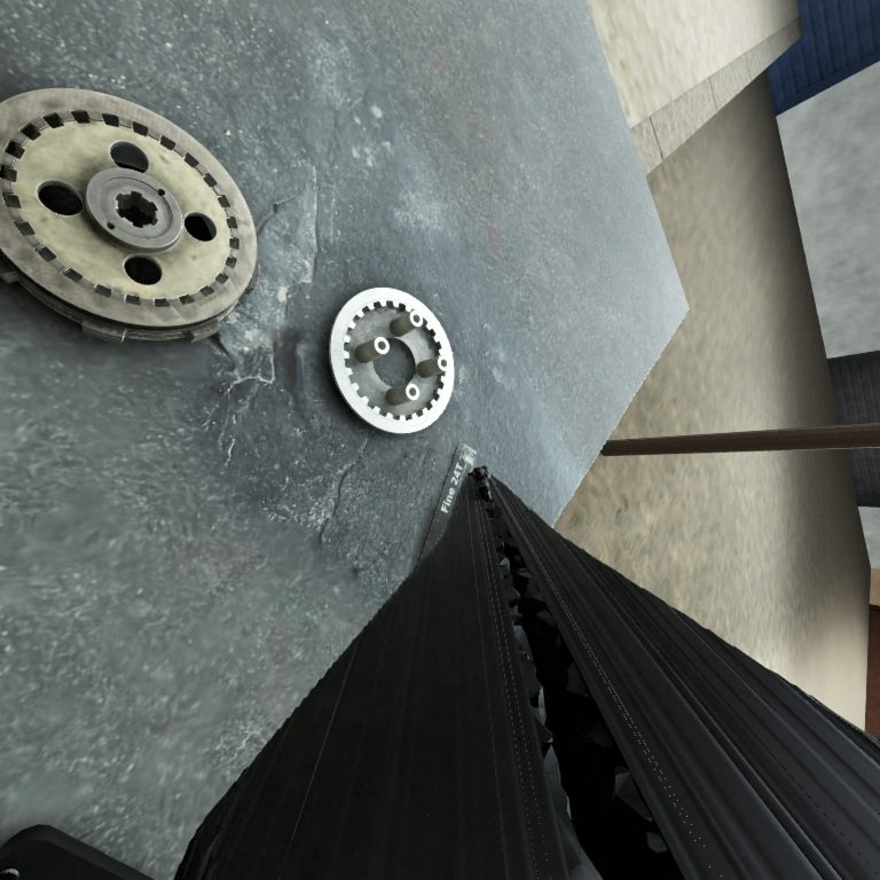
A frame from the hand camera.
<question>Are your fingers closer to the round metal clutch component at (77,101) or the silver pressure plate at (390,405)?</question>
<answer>The silver pressure plate is closer.</answer>
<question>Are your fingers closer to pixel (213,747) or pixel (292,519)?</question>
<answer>Pixel (292,519) is closer.</answer>
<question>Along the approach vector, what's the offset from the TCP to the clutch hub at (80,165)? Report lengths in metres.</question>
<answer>Close to 0.151 m.</answer>
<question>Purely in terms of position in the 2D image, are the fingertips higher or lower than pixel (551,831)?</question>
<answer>The fingertips are higher in the 2D image.</answer>
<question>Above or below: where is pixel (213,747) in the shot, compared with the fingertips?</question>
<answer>Pixel (213,747) appears below the fingertips in the shot.</answer>
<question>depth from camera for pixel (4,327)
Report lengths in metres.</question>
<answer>Roughly 0.186 m from the viewpoint.</answer>
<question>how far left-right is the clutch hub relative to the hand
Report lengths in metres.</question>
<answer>It's 0.173 m left.</answer>
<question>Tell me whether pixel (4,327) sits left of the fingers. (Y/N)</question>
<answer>Y</answer>
